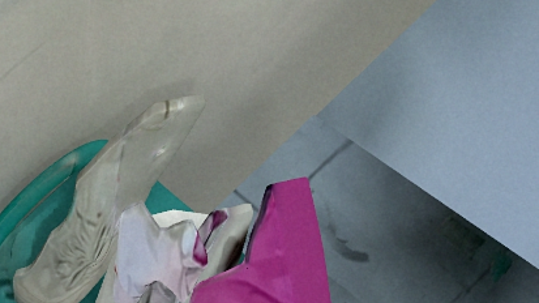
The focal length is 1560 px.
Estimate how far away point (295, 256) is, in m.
1.667
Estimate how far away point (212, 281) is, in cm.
163.1
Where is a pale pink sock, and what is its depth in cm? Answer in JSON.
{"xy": [182, 240], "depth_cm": 167.8}
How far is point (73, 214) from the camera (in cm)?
174.3
